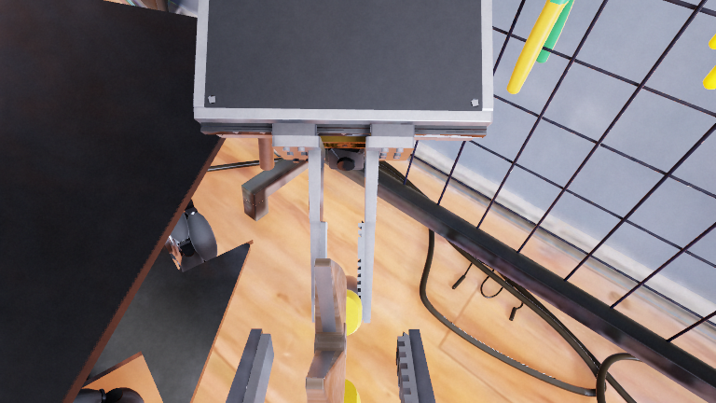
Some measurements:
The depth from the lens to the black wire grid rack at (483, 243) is 56.6cm.
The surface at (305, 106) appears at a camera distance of 20.7cm.
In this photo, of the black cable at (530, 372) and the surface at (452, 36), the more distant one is the black cable at (530, 372).
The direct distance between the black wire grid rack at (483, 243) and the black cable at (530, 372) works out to 18.8cm.
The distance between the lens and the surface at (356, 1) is 21.1cm.
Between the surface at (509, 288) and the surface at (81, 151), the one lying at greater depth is the surface at (509, 288).
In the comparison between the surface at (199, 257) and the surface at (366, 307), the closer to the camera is the surface at (366, 307).
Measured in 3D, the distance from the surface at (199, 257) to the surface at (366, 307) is 31.0cm.
